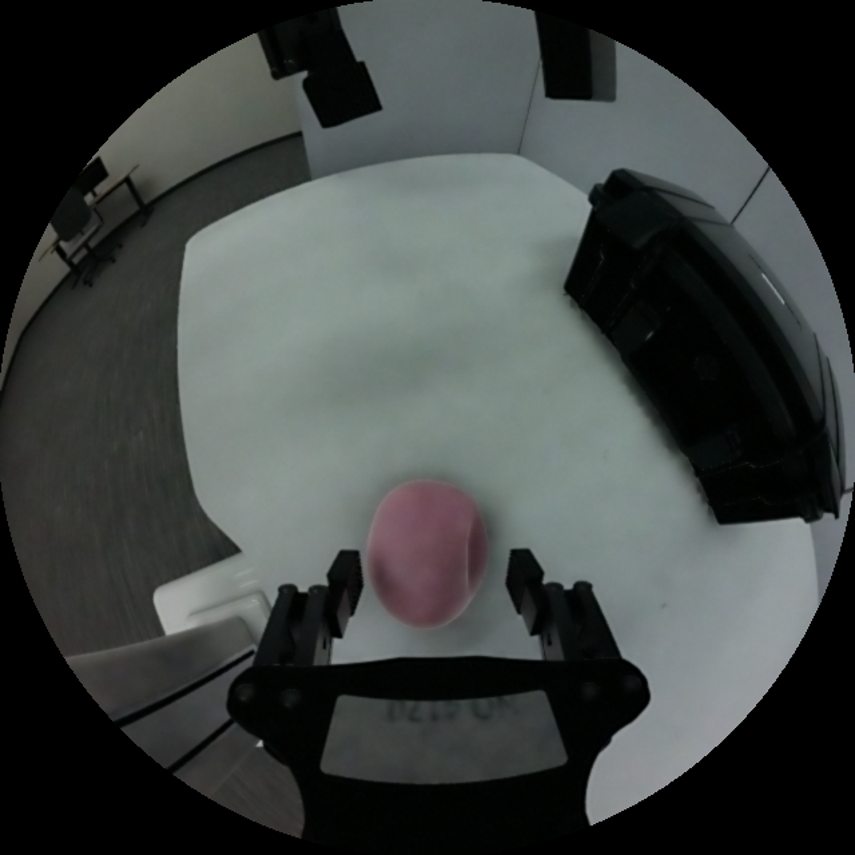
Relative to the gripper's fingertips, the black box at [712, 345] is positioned 17.1 cm to the right, 10.3 cm up and 2.9 cm forward.
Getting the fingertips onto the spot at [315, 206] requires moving 13.9 cm to the left, 29.4 cm up and 21.8 cm forward.
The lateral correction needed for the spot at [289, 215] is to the left.
